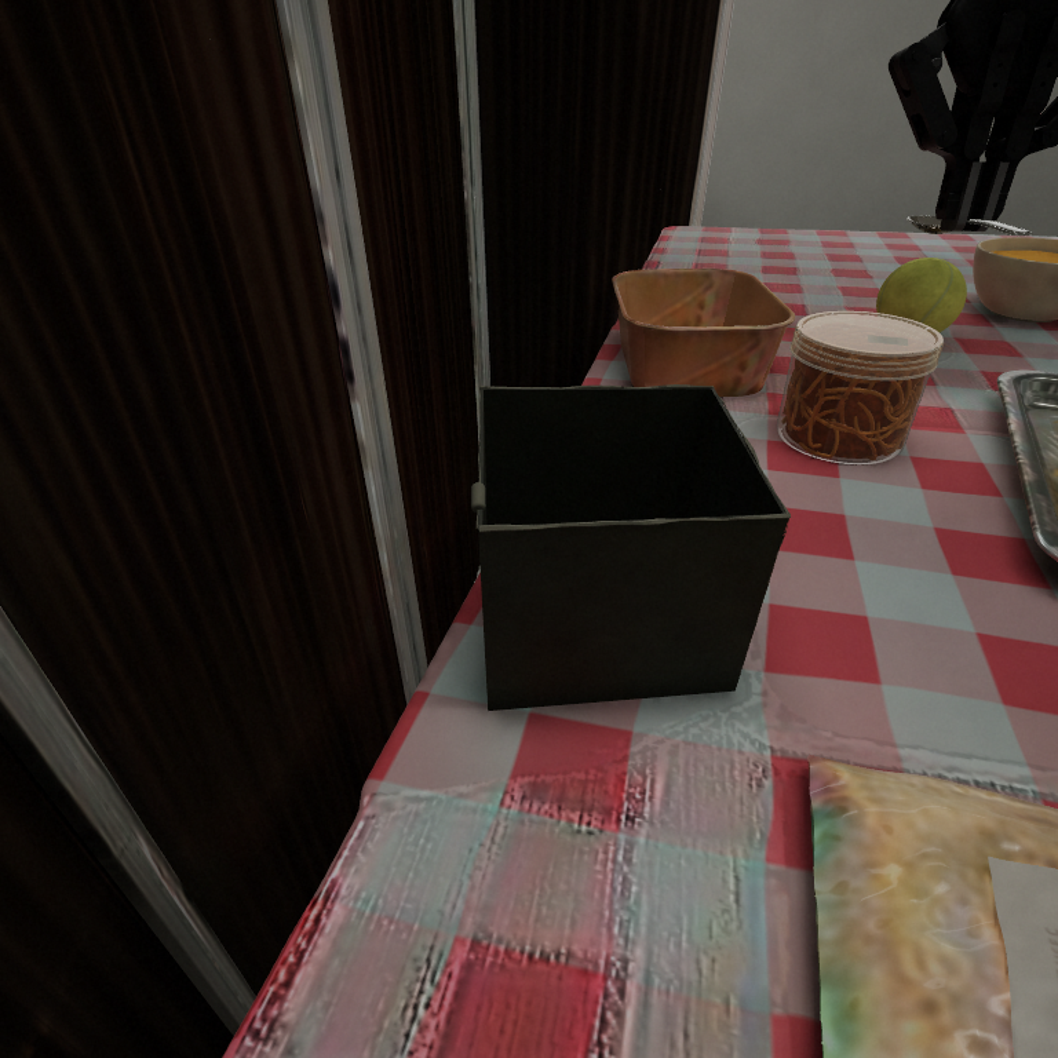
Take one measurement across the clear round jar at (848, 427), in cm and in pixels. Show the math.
Actual size ≈ 5.3 cm
Edges: (844, 464), (855, 379)
Size in the image = √((855 - 844)² + (464 - 379)²) = 86 px
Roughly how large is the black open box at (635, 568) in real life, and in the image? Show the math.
Actual size ≈ 13.4 cm
Edges: (620, 385), (646, 698)
Size in the image = √((646 - 620)² + (698 - 385)²) = 314 px
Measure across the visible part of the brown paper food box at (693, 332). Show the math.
Actual size ≈ 12.4 cm
Edges: (619, 332), (784, 332)
Size in the image = 784 - 619 = 165 px
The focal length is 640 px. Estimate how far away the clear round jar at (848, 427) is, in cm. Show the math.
Depth = focal length · actual size / size in the image = 640 · 5.3 / 86 = 39.4 cm
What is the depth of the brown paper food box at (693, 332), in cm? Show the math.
Depth = focal length · actual size / size in the image = 640 · 12.4 / 165 = 48.1 cm
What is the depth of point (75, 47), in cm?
31.0
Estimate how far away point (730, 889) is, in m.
0.189
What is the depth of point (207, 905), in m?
0.495
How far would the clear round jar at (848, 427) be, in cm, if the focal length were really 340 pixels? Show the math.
Depth = focal length · actual size / size in the image = 340 · 5.3 / 86 = 21.0 cm
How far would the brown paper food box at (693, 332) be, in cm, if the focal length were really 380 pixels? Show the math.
Depth = focal length · actual size / size in the image = 380 · 12.4 / 165 = 28.6 cm
